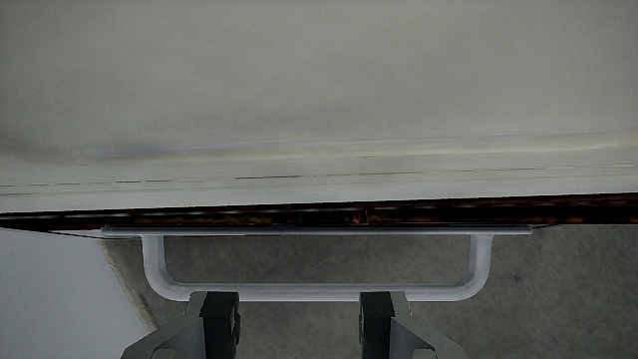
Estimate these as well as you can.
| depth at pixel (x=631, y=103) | 150 mm |
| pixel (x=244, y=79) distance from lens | 129 mm |
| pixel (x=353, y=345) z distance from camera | 425 mm |
